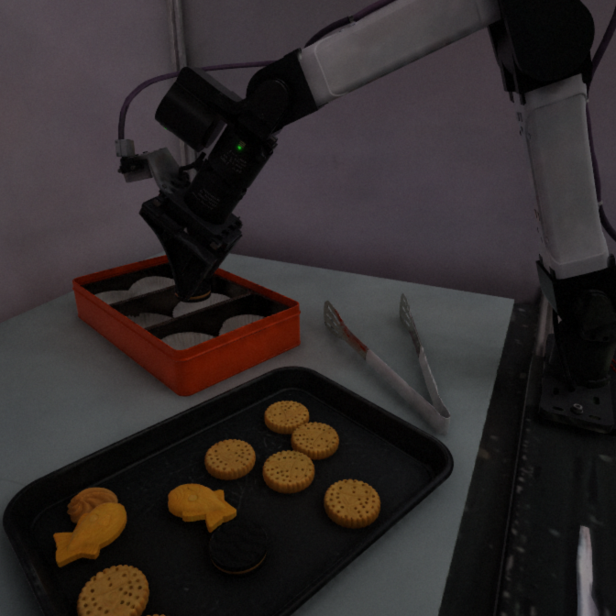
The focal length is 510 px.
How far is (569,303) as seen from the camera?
55.4cm

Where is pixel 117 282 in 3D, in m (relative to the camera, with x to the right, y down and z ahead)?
(-0.312, -0.041, 0.825)

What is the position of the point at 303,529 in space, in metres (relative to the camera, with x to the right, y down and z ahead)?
(-0.004, 0.185, 0.424)

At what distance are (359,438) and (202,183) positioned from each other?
32.5 centimetres

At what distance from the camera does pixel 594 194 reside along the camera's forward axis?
514 millimetres

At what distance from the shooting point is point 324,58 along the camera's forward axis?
48.8 centimetres

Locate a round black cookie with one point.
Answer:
[236, 556]

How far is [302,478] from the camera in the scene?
0.461m

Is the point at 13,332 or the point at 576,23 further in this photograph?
the point at 13,332

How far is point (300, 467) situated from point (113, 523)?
167 millimetres

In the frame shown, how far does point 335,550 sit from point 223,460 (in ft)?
0.448

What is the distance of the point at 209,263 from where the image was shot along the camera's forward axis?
1.875 feet

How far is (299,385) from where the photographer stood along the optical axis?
0.611 m

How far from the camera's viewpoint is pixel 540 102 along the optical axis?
47.7cm

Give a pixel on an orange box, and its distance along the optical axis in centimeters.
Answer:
[202, 368], 60.1 centimeters

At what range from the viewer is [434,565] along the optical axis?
0.397m

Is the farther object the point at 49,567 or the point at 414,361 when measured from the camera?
the point at 414,361

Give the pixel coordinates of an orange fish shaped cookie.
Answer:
[104,522]

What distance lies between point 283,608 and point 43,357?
1.657ft

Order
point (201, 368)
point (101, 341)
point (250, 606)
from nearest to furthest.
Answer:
point (250, 606) < point (201, 368) < point (101, 341)
